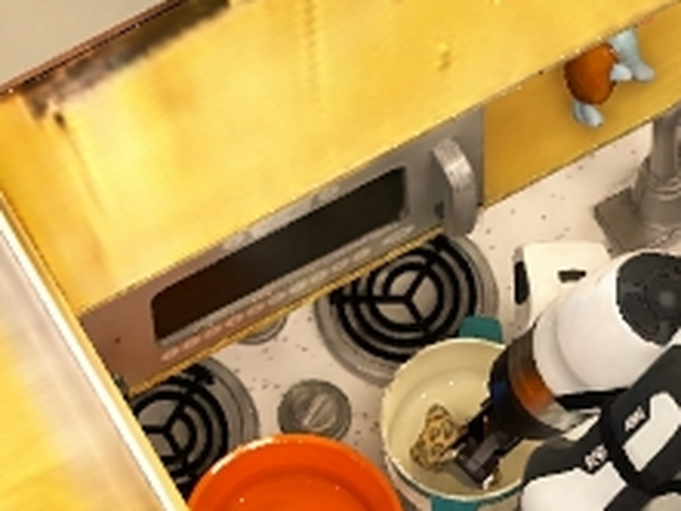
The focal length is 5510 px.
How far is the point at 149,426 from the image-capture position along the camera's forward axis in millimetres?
3972

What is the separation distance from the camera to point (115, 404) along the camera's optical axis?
11.472 feet

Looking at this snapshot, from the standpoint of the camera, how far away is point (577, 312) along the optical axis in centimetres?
361.8

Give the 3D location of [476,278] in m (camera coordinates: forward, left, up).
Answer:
(4.018, -0.099, -0.017)

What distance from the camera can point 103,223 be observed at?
3.59 m

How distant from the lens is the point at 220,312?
371.7 cm

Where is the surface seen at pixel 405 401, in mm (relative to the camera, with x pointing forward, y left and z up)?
(3959, -47, -105)

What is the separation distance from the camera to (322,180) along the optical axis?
3597 millimetres

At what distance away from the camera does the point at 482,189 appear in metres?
3.76

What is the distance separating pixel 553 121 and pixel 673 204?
20.8 cm

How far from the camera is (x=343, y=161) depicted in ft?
11.82
